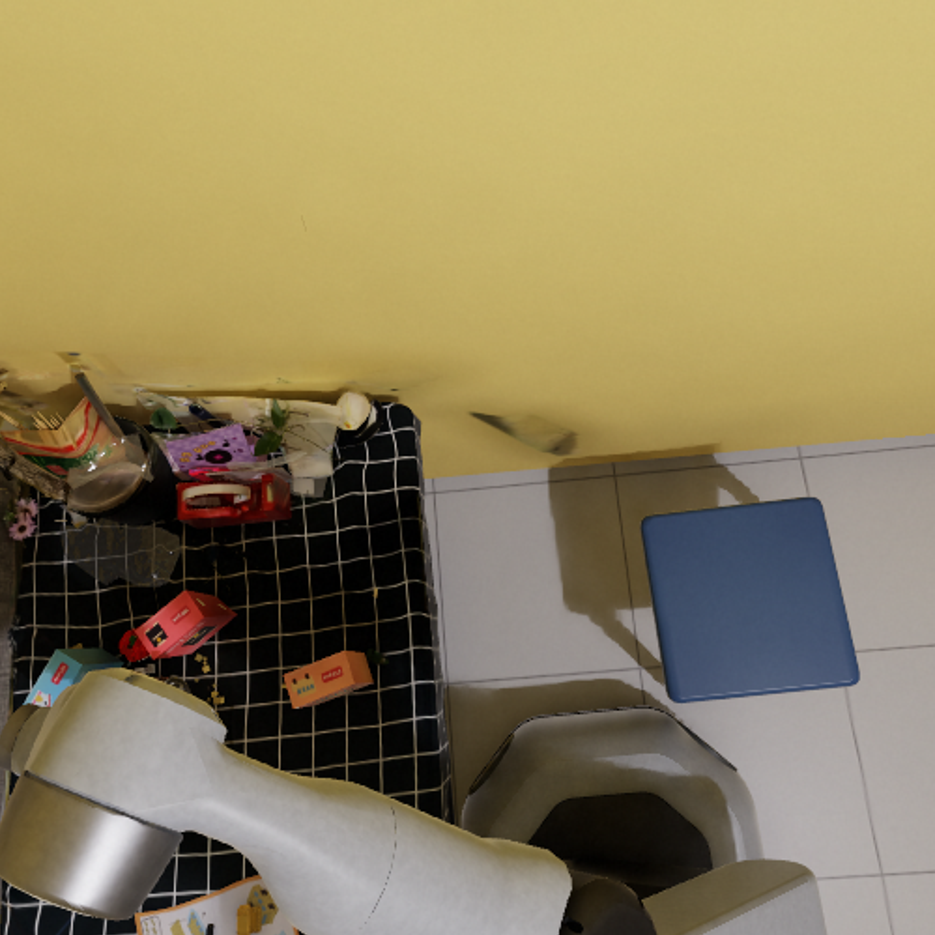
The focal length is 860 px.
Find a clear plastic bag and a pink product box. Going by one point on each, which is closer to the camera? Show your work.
Clear plastic bag: pixel (128, 561), depth: about 115.9 cm
Pink product box: pixel (195, 610), depth: about 104.9 cm
Depths: 104.9 < 115.9
Answer: pink product box
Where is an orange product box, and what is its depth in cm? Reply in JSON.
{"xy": [313, 676], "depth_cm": 101.2}
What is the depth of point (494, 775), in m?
1.546
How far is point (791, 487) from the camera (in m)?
1.846
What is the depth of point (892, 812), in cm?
166.0
